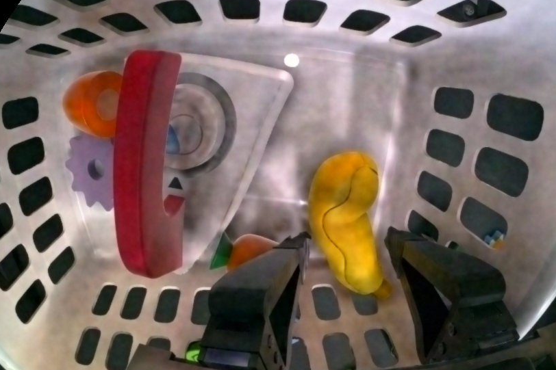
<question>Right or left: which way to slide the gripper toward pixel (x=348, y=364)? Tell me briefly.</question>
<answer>Pretty sure it's right.</answer>
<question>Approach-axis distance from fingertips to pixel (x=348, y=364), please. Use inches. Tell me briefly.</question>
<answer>0.7 inches forward.</answer>
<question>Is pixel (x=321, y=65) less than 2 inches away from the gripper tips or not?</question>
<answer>Nope</answer>
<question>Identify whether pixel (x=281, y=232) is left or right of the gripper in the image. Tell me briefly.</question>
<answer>From what I can see, left.</answer>
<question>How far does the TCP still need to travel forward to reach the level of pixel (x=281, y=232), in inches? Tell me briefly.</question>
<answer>About 0.3 inches.</answer>
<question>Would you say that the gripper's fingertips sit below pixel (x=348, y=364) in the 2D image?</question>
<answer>Nope.</answer>
